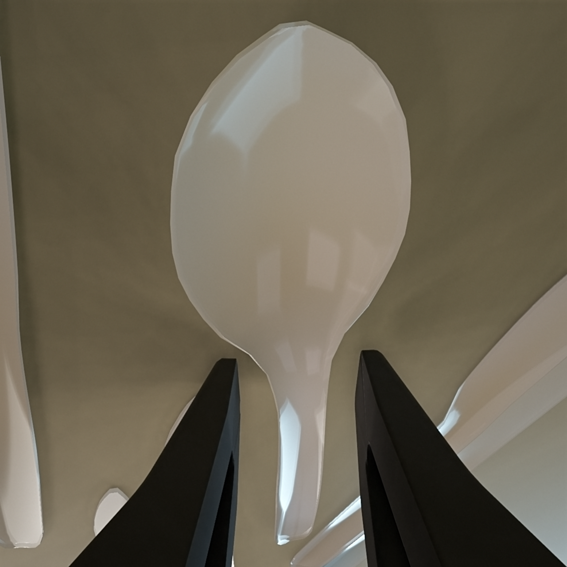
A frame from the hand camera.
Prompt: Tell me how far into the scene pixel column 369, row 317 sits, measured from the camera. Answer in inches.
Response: The camera is 4.0 in from pixel column 369, row 317.

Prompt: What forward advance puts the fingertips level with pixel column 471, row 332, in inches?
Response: 0.4 in ahead.

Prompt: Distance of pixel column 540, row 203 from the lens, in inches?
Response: The camera is 3.4 in from pixel column 540, row 203.

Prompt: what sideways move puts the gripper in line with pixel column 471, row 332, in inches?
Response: About 1.3 in to the right, I think.

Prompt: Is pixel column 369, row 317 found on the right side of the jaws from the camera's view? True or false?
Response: true

